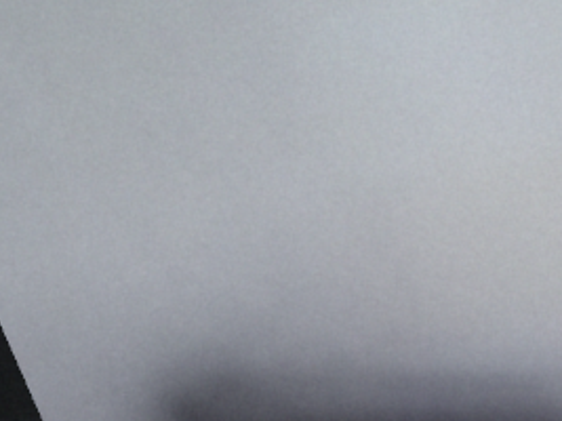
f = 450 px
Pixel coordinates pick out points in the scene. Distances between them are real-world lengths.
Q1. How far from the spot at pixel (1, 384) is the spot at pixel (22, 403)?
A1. ~32 mm

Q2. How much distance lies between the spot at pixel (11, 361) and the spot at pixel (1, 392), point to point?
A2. ~44 mm

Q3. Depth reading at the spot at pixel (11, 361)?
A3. ~590 mm

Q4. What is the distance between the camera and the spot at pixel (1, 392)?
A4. ~599 mm

